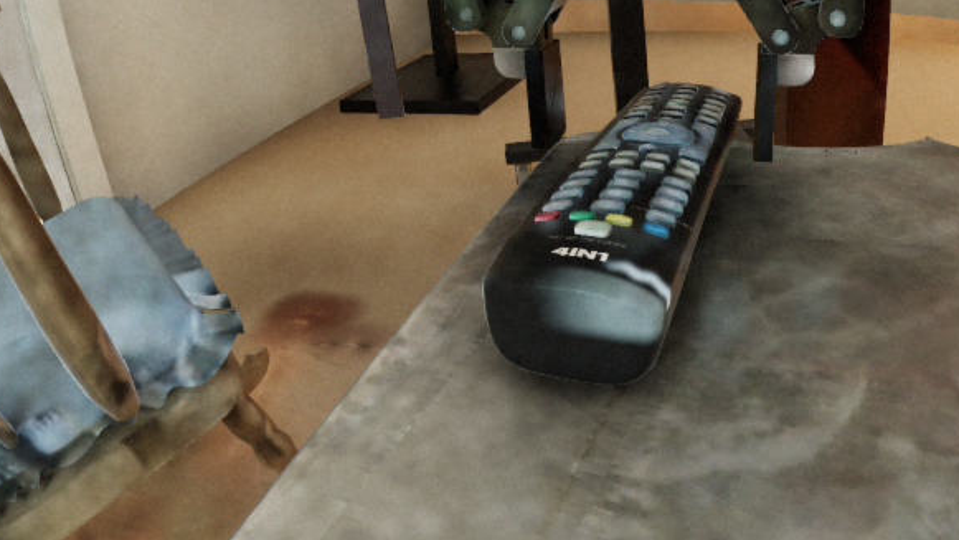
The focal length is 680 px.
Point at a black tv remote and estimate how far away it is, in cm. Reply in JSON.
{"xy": [571, 294], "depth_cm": 14.6}
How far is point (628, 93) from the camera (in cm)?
150.9
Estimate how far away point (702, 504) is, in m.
0.123
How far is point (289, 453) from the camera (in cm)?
51.6
